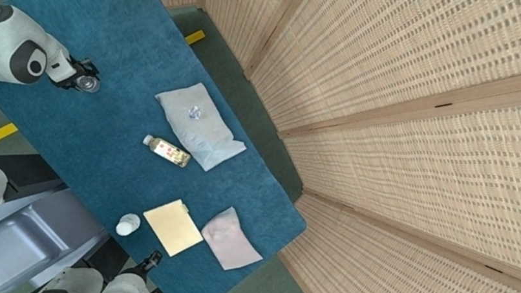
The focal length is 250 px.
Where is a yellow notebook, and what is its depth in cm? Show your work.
Position in the image: (185, 233)
Edges: (162, 205), (185, 248)
Size in pixels = √((185 − 162)² + (248 − 205)²) = 49 px
True size ≈ 21.6 cm
Depth = focal length × true size ÷ size in pixels = 250 × 21.6 ÷ 49 = 110.2 cm
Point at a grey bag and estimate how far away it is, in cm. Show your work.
Position in the image: (193, 129)
Edges: (175, 89), (224, 159)
Size in pixels = √((224 − 175)² + (159 − 89)²) = 85 px
True size ≈ 35.3 cm
Depth = focal length × true size ÷ size in pixels = 250 × 35.3 ÷ 85 = 103.8 cm
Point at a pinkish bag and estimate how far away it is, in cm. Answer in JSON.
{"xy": [228, 238], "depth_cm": 112.7}
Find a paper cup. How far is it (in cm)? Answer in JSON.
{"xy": [126, 226], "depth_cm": 96.2}
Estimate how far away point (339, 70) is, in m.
0.92
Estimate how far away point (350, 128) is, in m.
1.05
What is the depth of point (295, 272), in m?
1.37
